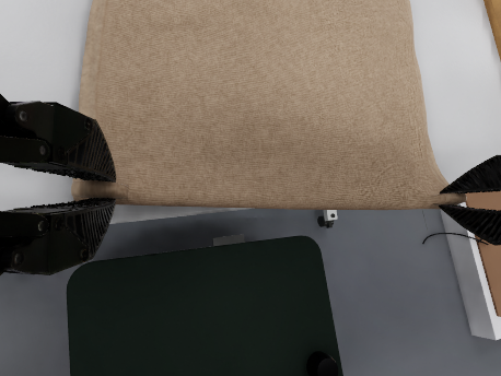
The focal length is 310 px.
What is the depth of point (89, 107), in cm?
22.1
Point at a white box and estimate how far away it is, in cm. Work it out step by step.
Location: (477, 286)
Endpoints: (464, 236), (490, 338)
Apparent span = √((490 - 464)² + (338 - 236)²) = 105 px
True span ≈ 41.1 cm
Depth = focal length · true span / apparent span = 310 · 41.1 / 105 = 121.3 cm
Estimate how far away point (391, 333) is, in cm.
119.5
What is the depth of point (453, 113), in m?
0.355
